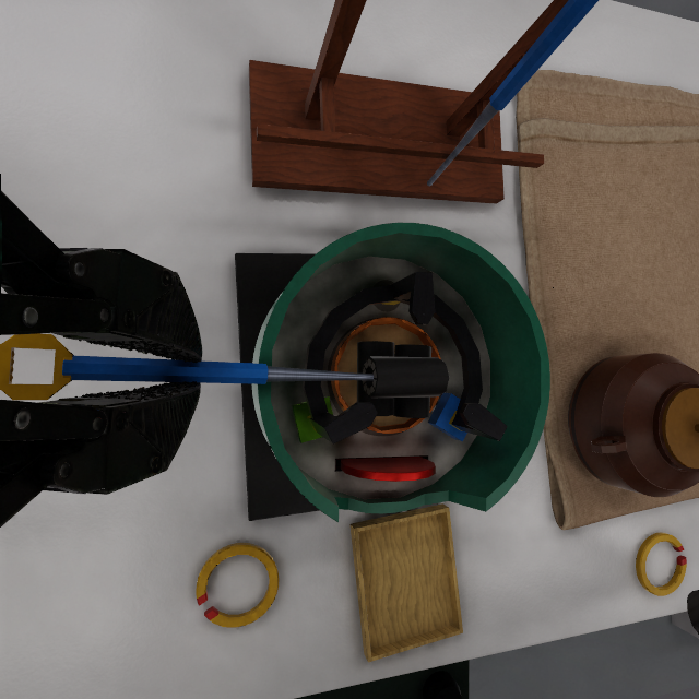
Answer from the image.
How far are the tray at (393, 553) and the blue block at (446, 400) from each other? 13.6 centimetres
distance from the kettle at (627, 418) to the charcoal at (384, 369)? 21.5 centimetres
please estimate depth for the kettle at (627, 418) 33.4 centimetres
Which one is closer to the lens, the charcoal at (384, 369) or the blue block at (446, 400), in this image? the charcoal
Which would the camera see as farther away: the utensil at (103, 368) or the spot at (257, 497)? the spot at (257, 497)
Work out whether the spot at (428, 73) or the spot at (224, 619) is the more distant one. the spot at (428, 73)
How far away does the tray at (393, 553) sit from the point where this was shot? 34.4 centimetres
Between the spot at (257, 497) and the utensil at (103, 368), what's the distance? 16.6 centimetres
